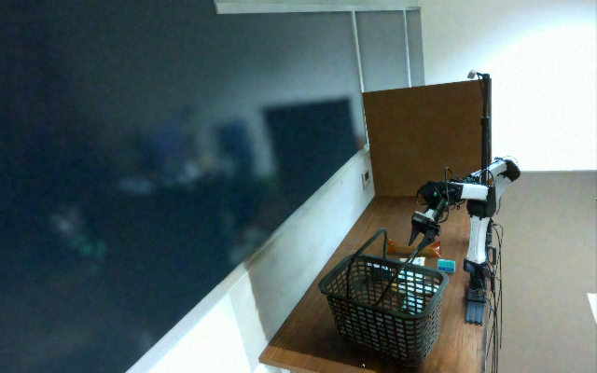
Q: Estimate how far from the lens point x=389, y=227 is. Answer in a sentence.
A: The depth of point x=389, y=227 is 2.38 m.
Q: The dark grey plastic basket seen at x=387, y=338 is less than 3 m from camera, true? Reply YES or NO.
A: YES
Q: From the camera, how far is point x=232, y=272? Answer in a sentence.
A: Point x=232, y=272 is at a depth of 1.45 m.
